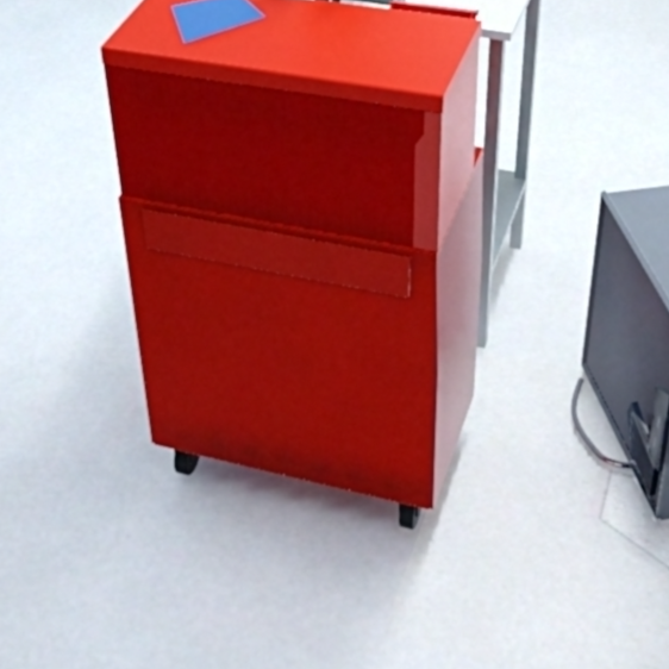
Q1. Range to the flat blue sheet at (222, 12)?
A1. Its depth is about 2.41 meters.

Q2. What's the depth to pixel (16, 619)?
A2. Roughly 2.76 meters from the viewpoint.

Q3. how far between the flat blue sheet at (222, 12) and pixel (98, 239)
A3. 1.38 meters

